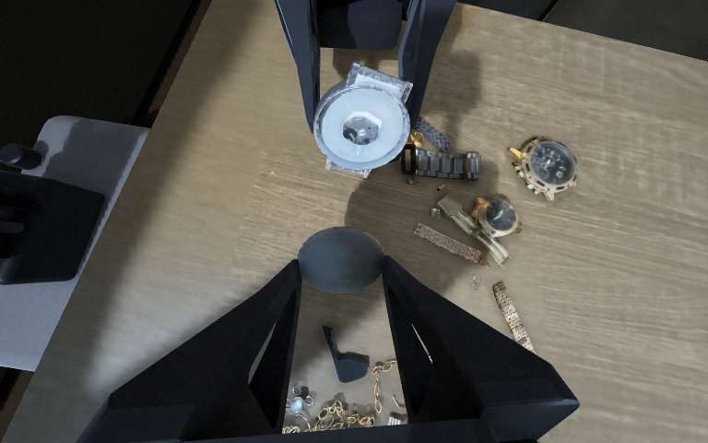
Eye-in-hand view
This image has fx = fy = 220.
**Given 36 centimetres, is the spot at (x=77, y=314) nearer the camera than that?
[A] No [B] Yes**
B

**Taking depth into account, what's the distance between the silver watch case at (x=365, y=77) and the wide grey steel watch band at (x=442, y=169)?
[A] 37.7 centimetres [B] 12.2 centimetres [C] 66.2 centimetres [D] 21.5 centimetres**
B

**Say the depth of the silver watch case at (x=365, y=77).
[A] 9.0 centimetres [B] 6.3 centimetres**
A

